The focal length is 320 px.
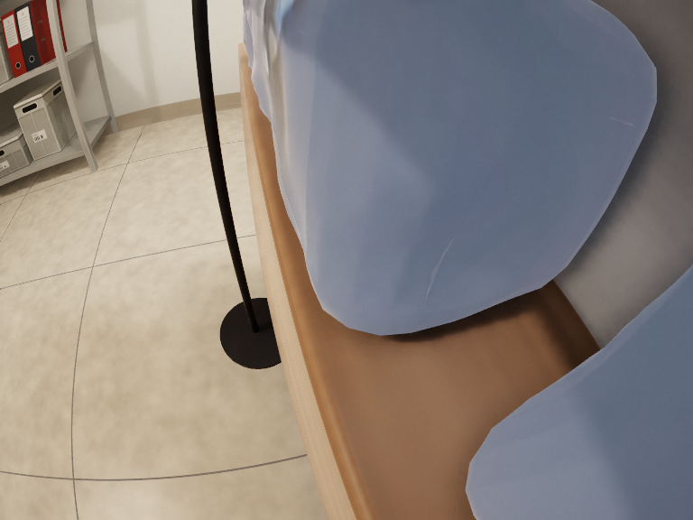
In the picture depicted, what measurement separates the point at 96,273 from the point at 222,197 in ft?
2.178

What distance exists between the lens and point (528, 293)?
105 millimetres

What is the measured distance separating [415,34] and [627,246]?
0.336 ft

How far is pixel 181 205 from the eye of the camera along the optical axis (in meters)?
0.952

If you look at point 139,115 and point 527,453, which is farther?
point 139,115

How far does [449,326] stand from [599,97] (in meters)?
0.075

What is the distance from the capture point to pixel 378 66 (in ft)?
0.117

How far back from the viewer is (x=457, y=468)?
0.065 metres

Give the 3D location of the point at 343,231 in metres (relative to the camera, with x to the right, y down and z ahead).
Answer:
(-0.001, -0.005, 0.057)

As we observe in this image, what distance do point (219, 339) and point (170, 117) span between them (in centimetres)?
134.8

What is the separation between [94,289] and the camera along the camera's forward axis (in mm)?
698

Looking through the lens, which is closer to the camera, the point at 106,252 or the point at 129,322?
the point at 129,322

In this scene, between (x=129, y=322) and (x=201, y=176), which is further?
(x=201, y=176)

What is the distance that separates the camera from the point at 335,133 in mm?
46

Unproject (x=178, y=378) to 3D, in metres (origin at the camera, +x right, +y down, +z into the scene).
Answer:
(-0.358, 0.253, 0.587)

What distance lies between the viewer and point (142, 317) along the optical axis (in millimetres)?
670

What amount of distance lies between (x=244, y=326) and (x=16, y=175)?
4.665 feet

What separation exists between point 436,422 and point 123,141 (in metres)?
1.752

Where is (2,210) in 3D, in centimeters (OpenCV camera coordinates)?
(-162.2, -23.2, 86.8)

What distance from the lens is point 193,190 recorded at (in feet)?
3.312

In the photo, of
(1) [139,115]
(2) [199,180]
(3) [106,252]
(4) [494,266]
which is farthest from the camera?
(1) [139,115]

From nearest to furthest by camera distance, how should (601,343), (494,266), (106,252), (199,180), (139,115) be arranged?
(494,266) → (601,343) → (106,252) → (199,180) → (139,115)

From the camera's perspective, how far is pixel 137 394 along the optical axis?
545mm
